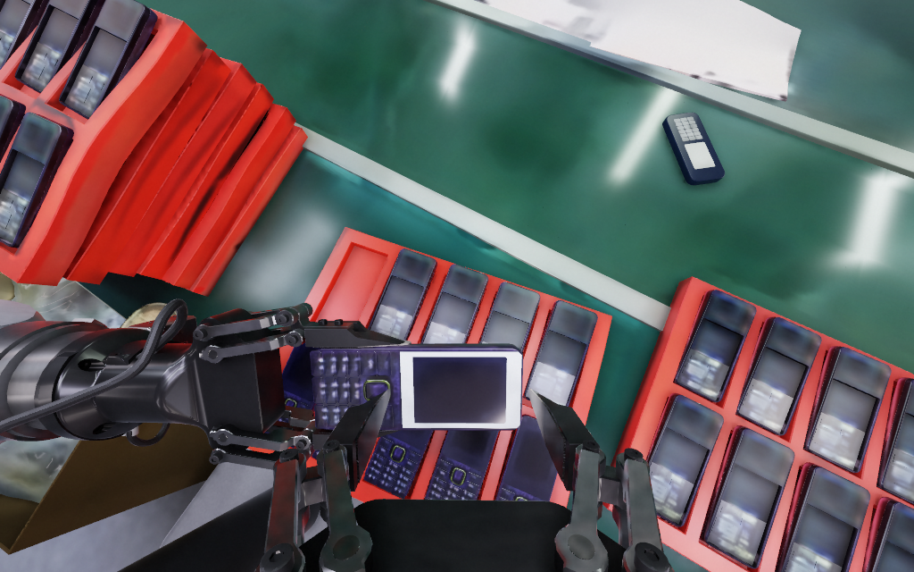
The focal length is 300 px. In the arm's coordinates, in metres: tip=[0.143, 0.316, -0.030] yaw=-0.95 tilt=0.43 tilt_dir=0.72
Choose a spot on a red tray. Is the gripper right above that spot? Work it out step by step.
Red tray: at (83, 175)
Going straight down, the gripper lands at: (459, 389)
Gap right in the image: about -0.369 m
Gap up in the image: about 0.192 m
Image right, in the arm's axes = (cos(yaw), sin(yaw)) = (cos(-0.95), sin(-0.95)) = (0.582, -0.813)
Image up, in the arm's axes = (-sin(yaw), cos(yaw)) = (0.813, 0.582)
Move = gap right * image right + gap up * image up = -0.369 * (0.582, -0.813) + 0.192 * (0.813, 0.582) = (-0.059, 0.412) m
Goal = tip + move = (0.143, 0.316) + (-0.059, 0.412) = (0.084, 0.728) m
Length of the move = sqrt((-0.059)^2 + 0.412^2) = 0.416 m
Lined up (within 0.02 m)? 0.416 >= 0.02, so no
